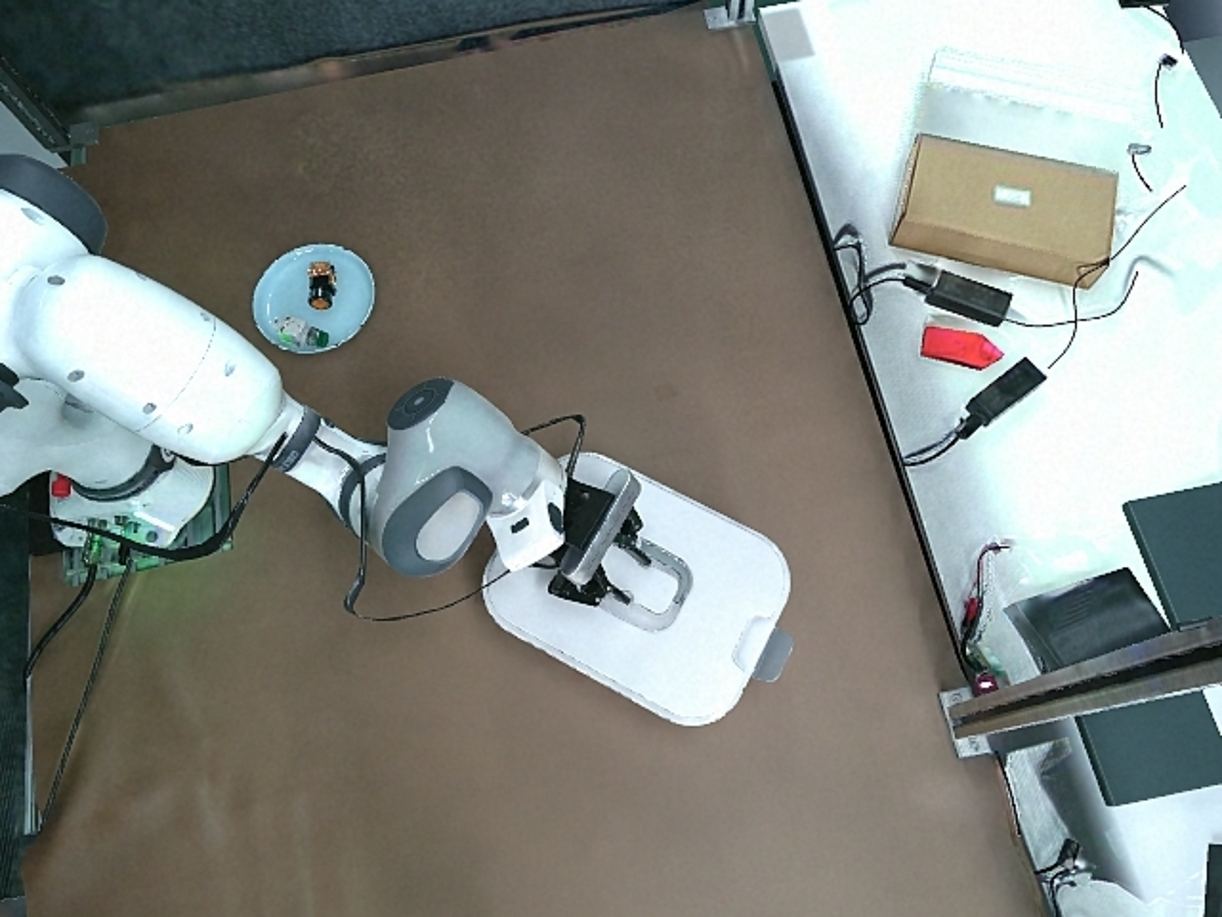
how far away is the orange black switch located at (325, 272) from the camera in this shot
In cm, please. No need to be exact. Spell it out.
one hundred forty centimetres
Wider than 30 centimetres? I mean the carton located at (995, 232). Yes or no?
no
Estimate, in the real 3D scene, the distance from the container located at (774, 654) to the blue plate located at (293, 291). In cm, please. No need to be exact. Spell it out.
eighty-nine centimetres
How far would I have to move to get from the orange black switch located at (325, 272) to the carton located at (995, 232) in a straight line in cm? No need to be exact. Spell it out.
ninety-eight centimetres
How long is the carton located at (995, 232) in reality in cm? No need to be exact. Spell it out.
thirty centimetres
